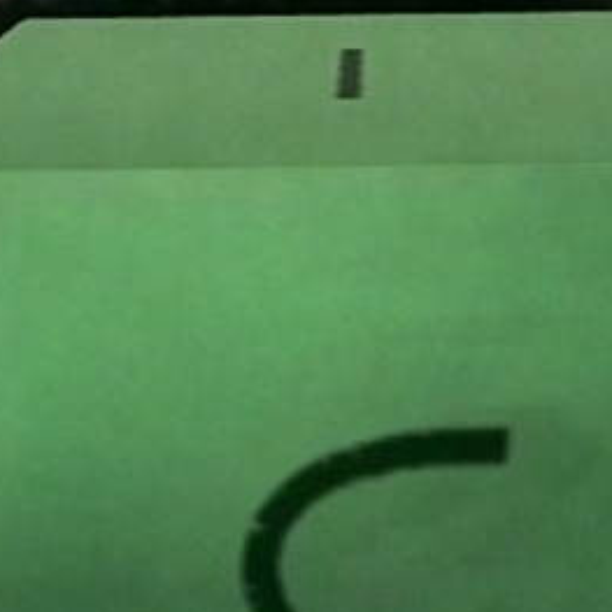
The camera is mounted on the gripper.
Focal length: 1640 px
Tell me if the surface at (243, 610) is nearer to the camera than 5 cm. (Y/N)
N
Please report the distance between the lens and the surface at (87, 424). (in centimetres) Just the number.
11.2
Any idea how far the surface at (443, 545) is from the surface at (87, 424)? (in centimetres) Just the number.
2.6
